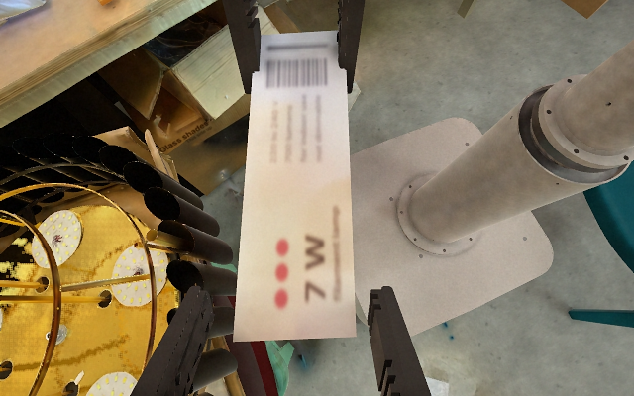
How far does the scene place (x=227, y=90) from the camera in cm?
71.4

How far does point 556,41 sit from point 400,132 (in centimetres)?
93.2

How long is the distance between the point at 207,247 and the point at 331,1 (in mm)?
1595

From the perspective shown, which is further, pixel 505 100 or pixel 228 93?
pixel 505 100

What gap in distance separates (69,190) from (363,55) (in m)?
1.316

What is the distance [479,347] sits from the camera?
1077 mm

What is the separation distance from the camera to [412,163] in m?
0.945

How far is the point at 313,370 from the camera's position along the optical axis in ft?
3.473

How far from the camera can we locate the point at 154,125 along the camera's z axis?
2.977ft

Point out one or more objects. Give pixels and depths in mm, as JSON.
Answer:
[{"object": "white small product box", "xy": [284, 168], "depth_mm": 111}]

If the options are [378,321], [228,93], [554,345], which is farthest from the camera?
[554,345]

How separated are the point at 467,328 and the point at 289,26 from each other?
123.7 centimetres

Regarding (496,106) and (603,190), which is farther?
(496,106)

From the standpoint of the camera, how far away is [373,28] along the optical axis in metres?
1.478

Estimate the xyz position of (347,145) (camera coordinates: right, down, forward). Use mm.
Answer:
(11, -20, 113)

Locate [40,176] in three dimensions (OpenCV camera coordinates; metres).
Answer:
(-0.402, -0.031, 0.435)

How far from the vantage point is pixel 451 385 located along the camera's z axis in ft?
3.426

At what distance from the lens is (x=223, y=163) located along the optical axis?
3.761ft
